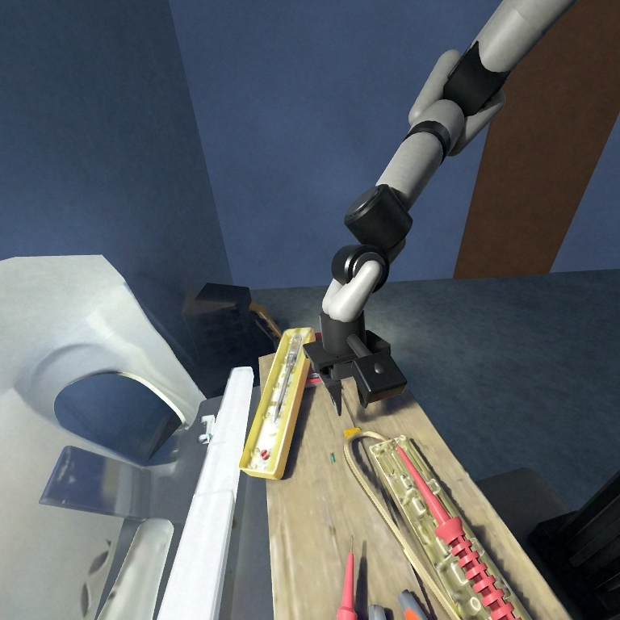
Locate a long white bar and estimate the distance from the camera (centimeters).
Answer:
(188, 574), 29.4 centimeters

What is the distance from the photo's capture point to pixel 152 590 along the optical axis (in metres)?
0.28

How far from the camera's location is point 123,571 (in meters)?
0.29

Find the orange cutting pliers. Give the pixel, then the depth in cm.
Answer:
(404, 600), 24.1 cm

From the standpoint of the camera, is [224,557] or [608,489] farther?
[608,489]

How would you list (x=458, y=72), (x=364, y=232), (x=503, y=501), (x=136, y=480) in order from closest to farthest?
(x=364, y=232)
(x=458, y=72)
(x=136, y=480)
(x=503, y=501)

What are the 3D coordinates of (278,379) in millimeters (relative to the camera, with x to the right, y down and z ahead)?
(-59, 128, 490)

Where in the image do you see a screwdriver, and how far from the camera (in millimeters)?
[289, 370], 483 millimeters

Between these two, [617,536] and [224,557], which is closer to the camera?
[224,557]

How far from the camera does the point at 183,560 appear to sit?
30.4cm

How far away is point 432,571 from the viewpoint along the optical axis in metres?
0.26

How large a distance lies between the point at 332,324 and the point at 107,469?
0.36m

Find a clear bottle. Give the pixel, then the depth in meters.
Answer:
(143,559), 0.299 meters

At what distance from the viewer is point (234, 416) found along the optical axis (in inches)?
18.40

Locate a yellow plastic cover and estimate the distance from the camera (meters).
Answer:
[265, 424], 0.416 meters

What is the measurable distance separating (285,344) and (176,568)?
1.160 ft

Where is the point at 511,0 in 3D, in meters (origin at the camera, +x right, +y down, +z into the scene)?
(0.237, -0.364, 0.312)

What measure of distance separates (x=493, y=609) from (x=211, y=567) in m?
0.28

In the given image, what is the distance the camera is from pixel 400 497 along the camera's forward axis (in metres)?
0.32

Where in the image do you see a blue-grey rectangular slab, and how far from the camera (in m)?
[106, 479], 0.352 m

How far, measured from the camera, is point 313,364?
316 millimetres

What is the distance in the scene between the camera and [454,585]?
0.25 meters

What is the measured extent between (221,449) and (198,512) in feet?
0.28
